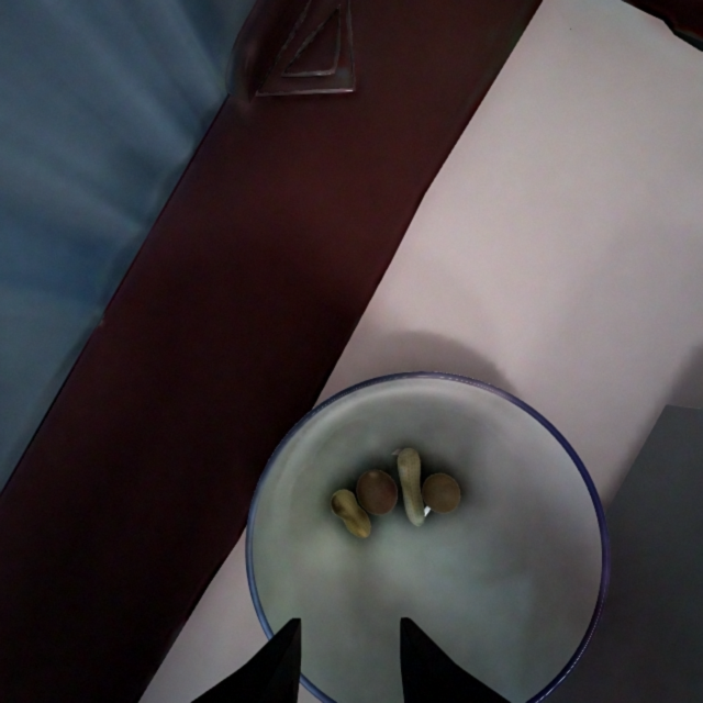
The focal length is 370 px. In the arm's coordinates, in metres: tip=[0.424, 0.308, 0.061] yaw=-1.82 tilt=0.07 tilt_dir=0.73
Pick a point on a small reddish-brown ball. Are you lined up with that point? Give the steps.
Small reddish-brown ball: pixel (378, 487)
Where the gripper would land: (359, 524)
Gap right in the picture: about 0.009 m
Gap up in the picture: about 0.020 m
Picture right, in the arm's axes = (cos(yaw), sin(yaw)) = (cos(-1.82), sin(-1.82)) = (-0.247, -0.969)
Picture up, in the arm's axes = (-sin(yaw), cos(yaw)) = (0.969, -0.247)
Move = gap right * picture right + gap up * picture up = 0.009 * (-0.247, -0.969) + 0.020 * (0.969, -0.247) = (0.017, -0.014) m
Target = tip + move = (0.424, 0.308) + (0.017, -0.014) = (0.441, 0.294) m
Distance to move = sqrt(0.017^2 + (-0.014)^2) = 0.022 m
Lined up (within 0.02 m)? 0.022 >= 0.02, so no
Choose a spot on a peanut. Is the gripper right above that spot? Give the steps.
Peanut: pixel (412, 487)
Where the gripper would land: (359, 524)
Gap right in the picture: about 0.028 m
Gap up in the picture: about 0.017 m
Picture right, in the arm's axes = (cos(yaw), sin(yaw)) = (cos(-1.82), sin(-1.82)) = (-0.247, -0.969)
Picture up, in the arm's axes = (-sin(yaw), cos(yaw)) = (0.969, -0.247)
Move = gap right * picture right + gap up * picture up = 0.028 * (-0.247, -0.969) + 0.017 * (0.969, -0.247) = (0.010, -0.031) m
Target = tip + move = (0.424, 0.308) + (0.010, -0.031) = (0.434, 0.277) m
Distance to move = sqrt(0.010^2 + (-0.031)^2) = 0.033 m
Lined up (within 0.02 m)? 0.033 >= 0.02, so no
